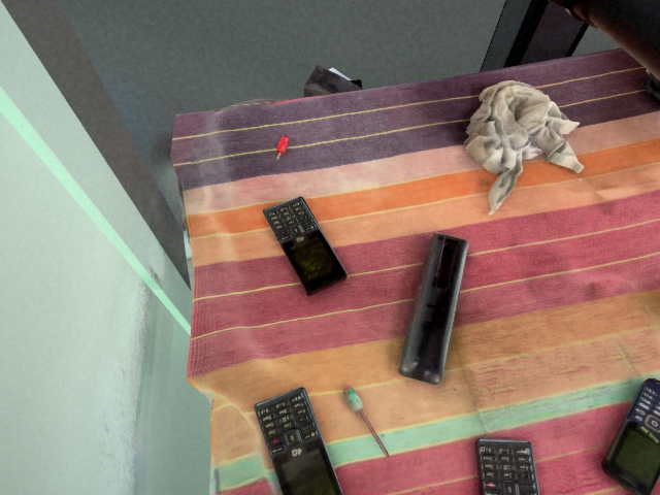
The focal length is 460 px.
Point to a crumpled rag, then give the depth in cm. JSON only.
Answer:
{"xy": [497, 137], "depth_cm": 61.6}

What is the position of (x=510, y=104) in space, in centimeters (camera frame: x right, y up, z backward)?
(25.9, 20.5, -66.1)

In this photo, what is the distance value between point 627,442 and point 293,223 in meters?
0.414

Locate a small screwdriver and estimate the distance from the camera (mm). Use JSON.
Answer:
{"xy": [354, 398], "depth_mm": 465}

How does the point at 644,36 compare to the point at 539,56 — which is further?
the point at 539,56

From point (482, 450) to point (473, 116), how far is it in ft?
1.442

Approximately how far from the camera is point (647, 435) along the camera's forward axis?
451mm

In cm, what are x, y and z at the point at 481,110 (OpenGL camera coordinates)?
(21.5, 19.5, -65.7)

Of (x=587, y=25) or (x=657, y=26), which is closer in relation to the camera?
(x=657, y=26)

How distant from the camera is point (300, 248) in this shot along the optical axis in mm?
541

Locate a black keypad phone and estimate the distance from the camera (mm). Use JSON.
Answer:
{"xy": [288, 447], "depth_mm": 442}

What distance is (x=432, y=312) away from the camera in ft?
1.642

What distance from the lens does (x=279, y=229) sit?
55.3 cm

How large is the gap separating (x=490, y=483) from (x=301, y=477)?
6.93 inches

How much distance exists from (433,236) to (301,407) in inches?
9.74

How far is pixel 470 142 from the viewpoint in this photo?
62.9 cm

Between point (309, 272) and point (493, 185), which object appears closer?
point (309, 272)

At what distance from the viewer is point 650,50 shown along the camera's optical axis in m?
0.286

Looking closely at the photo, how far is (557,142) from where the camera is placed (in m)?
0.622

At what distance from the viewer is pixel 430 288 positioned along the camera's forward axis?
51.5 centimetres

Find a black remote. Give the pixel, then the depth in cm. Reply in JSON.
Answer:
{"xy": [428, 362], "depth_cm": 47.9}
